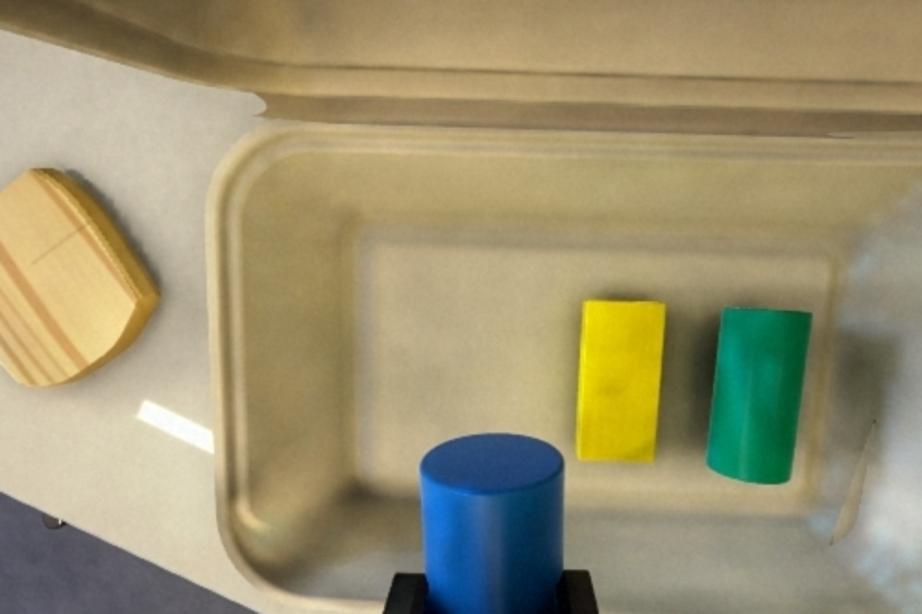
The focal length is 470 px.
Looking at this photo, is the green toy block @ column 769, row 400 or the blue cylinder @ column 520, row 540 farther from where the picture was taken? the green toy block
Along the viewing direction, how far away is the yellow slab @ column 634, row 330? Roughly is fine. 0.16 m
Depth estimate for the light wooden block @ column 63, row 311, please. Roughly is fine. 0.18 m
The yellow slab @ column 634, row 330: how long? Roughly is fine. 0.06 m
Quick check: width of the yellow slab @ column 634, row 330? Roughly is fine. 0.03 m
